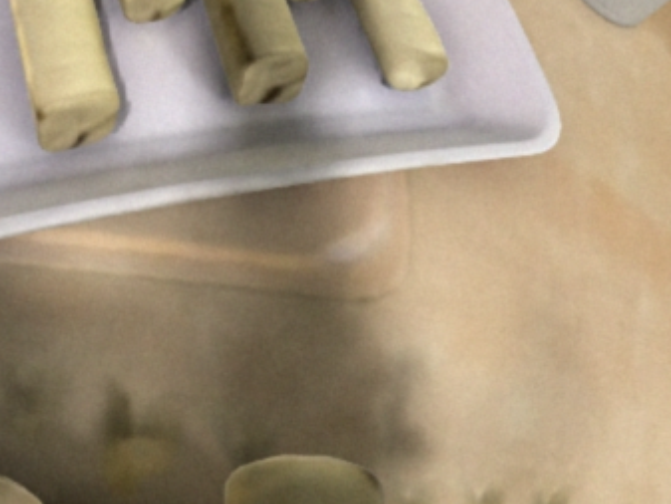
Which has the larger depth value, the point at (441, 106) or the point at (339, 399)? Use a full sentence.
Of the point at (441, 106) and the point at (339, 399), the one farther from the camera is the point at (441, 106).
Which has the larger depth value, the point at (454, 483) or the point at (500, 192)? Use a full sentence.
Of the point at (454, 483) and the point at (500, 192), the one farther from the camera is the point at (500, 192).
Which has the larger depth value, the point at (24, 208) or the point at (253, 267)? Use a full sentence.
Of the point at (24, 208) and the point at (253, 267), the one farther from the camera is the point at (253, 267).
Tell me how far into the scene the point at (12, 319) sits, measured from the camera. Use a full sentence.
Looking through the camera, the point at (12, 319) is about 16 cm away.
